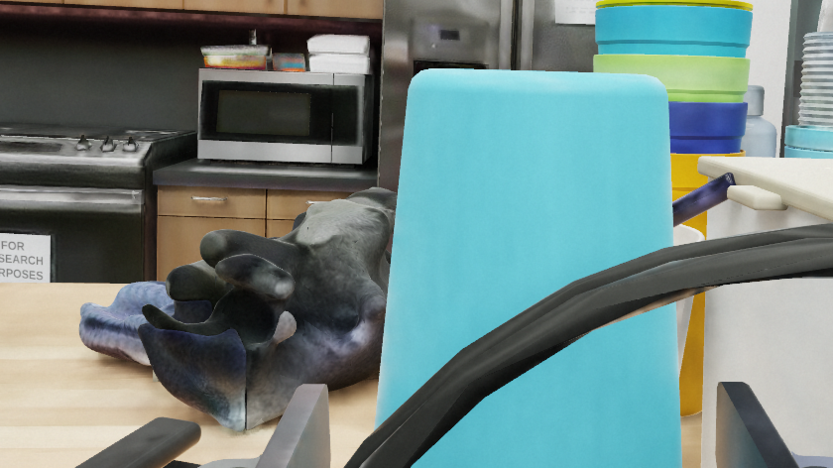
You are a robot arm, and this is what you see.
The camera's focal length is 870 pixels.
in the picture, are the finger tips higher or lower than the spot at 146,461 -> The finger tips are higher in the picture.
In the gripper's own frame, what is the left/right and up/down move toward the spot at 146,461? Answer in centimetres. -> Aligning the claw with the spot at 146,461 in the tool frame takes 15.1 centimetres to the left and 9.4 centimetres down.
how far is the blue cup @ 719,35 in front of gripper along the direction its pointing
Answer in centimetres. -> Approx. 26.7 centimetres.
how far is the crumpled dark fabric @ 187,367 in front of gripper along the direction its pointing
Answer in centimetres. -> Approx. 21.7 centimetres.
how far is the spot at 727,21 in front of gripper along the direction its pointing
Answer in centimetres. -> Approx. 27.0 centimetres.
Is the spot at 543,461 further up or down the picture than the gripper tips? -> The spot at 543,461 is further down in the picture.
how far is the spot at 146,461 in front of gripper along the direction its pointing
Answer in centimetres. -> Approx. 13.3 centimetres.
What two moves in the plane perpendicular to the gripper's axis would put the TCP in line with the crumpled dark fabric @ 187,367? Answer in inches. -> Move the gripper 6.4 inches to the left and 3.6 inches down.
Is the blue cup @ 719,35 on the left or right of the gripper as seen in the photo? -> I'd say right.
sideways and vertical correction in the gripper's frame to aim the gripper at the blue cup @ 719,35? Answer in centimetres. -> To center the blue cup @ 719,35 on the tool axis, the gripper moves 10.7 centimetres to the right and 7.1 centimetres up.
